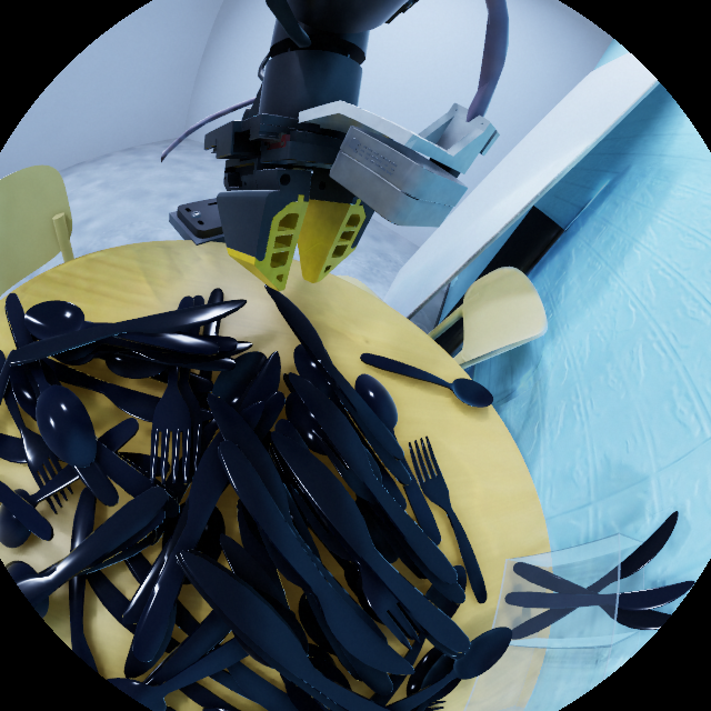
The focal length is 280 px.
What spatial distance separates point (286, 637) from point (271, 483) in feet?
0.244

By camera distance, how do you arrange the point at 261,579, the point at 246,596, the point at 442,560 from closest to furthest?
the point at 246,596 → the point at 261,579 → the point at 442,560

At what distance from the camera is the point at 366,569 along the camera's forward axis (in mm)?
108

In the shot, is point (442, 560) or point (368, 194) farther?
point (442, 560)

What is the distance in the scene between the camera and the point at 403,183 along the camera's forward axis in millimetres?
77

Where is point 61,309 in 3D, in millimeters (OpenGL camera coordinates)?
(-182, 29, -105)

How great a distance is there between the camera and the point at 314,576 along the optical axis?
9.9 cm

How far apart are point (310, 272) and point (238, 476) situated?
0.136m

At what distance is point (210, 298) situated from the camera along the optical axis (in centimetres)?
20.1

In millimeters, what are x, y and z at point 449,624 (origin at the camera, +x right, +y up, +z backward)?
(47, -136, -90)

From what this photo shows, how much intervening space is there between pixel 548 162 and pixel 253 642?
3.060 feet

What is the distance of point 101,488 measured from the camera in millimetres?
84

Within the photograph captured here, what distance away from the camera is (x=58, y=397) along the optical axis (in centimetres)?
8.4

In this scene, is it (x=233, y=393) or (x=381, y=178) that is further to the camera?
(x=233, y=393)

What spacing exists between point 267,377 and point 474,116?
0.575ft

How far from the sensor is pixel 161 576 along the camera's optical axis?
7.7cm

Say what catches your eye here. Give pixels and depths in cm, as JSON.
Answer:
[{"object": "dark knife", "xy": [360, 409], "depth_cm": 18.6}, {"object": "yellow chair", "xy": [499, 299], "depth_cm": 55.7}, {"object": "spoon", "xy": [57, 414], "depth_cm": 7.9}]

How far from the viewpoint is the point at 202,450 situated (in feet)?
0.437
